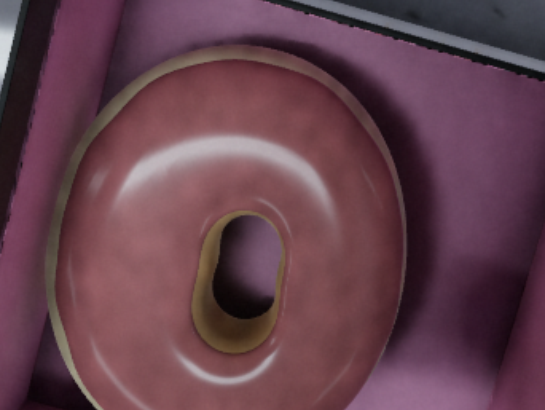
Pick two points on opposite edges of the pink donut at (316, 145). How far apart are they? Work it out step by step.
True size: about 8.3 cm
Edges: (46, 252), (406, 252)
Size in pixels = 406 - 46 = 360 px
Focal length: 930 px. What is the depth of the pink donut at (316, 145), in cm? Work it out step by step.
Depth = focal length * true size / size in pixels = 930 * 8.3 / 360 = 21.4 cm
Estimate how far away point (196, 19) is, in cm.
23.3
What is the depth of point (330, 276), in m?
0.211
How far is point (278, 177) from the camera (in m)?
0.208
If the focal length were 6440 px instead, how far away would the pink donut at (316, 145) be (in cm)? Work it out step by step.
Depth = focal length * true size / size in pixels = 6440 * 8.3 / 360 = 148.5 cm
